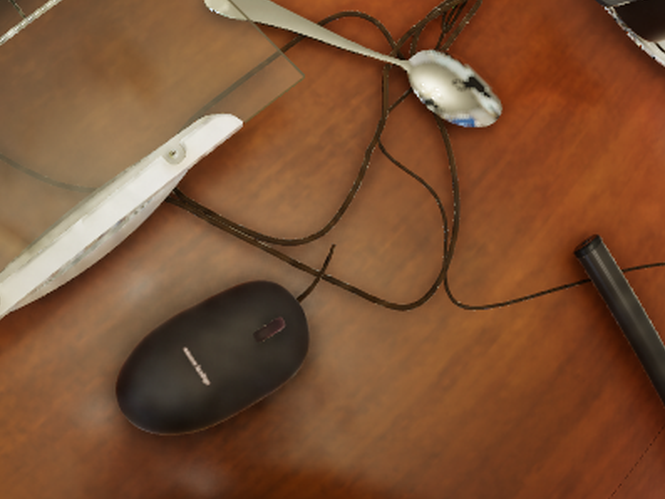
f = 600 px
Out of the black computer mouse at (200,377) and the silver spoon at (463,87), the one further from the camera is the silver spoon.
The depth of the long black bar at (597,265) is 33.6 cm.
In the depth comparison of the spot at pixel (62,238) and the spot at pixel (325,30), the closer one is the spot at pixel (62,238).
From the black computer mouse at (200,377) to the long black bar at (597,265) it is 23.3 cm.
The spot at pixel (230,352) lies at roughly 28.2 cm from the camera.
